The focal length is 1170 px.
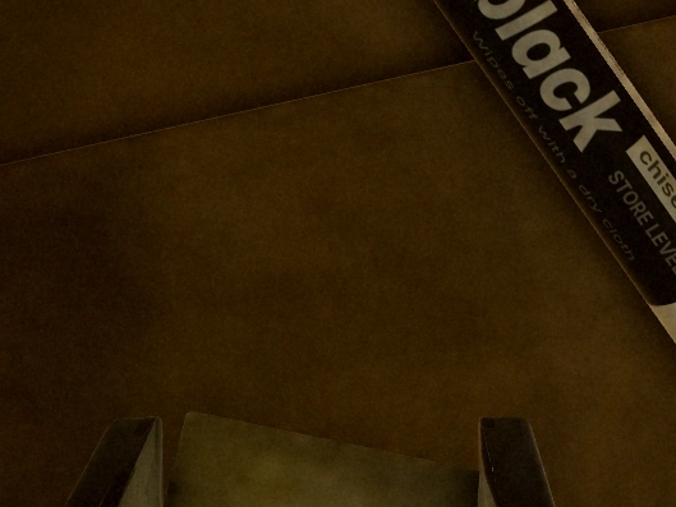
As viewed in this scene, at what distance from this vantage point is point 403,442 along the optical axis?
21.5 cm

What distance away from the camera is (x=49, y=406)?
220mm

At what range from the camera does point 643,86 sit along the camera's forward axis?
0.191 metres

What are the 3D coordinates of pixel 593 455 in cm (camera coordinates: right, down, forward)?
(4.7, 3.7, 21.3)

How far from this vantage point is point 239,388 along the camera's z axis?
0.215 m

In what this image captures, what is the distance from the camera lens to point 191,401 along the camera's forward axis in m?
0.217

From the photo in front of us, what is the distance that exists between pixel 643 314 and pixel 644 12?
5.2 cm

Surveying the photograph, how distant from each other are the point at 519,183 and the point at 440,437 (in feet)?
0.164

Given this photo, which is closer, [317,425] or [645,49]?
[645,49]

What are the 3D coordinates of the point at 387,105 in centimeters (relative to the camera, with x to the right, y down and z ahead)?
(0.8, -2.5, 19.6)

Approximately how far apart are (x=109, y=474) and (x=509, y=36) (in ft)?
0.282

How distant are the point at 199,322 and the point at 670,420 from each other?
8.7cm

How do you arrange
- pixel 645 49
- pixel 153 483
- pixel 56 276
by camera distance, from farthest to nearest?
pixel 56 276 → pixel 645 49 → pixel 153 483

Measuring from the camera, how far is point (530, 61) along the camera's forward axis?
0.175 meters

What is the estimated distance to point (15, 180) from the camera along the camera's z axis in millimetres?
206

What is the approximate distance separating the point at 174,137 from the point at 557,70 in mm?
67

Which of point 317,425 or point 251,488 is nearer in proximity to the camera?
point 251,488

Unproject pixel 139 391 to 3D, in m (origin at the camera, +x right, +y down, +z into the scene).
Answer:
(-0.037, 0.025, 0.217)

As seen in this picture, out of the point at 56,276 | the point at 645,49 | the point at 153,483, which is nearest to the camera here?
the point at 153,483

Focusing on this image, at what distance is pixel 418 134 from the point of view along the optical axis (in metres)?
0.197

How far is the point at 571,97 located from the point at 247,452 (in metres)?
0.071

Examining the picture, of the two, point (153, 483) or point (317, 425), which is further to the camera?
point (317, 425)

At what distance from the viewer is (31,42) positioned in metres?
0.203
